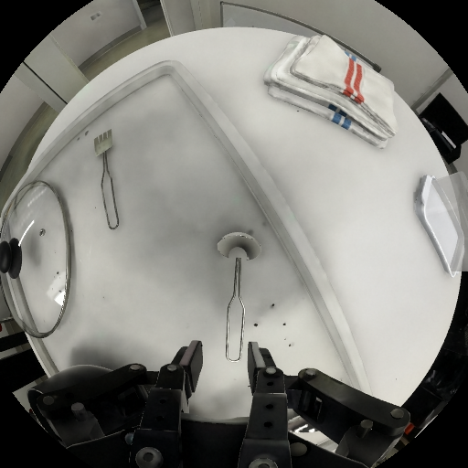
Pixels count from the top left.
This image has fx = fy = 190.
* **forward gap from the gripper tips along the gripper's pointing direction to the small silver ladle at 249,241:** 4.0 centimetres
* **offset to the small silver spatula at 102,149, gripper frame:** 16.0 centimetres left; 19.9 centimetres up; 4.2 centimetres forward
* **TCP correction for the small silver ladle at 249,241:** 2.0 centimetres right; 8.4 centimetres up
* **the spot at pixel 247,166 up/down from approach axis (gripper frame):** 14.8 centimetres up
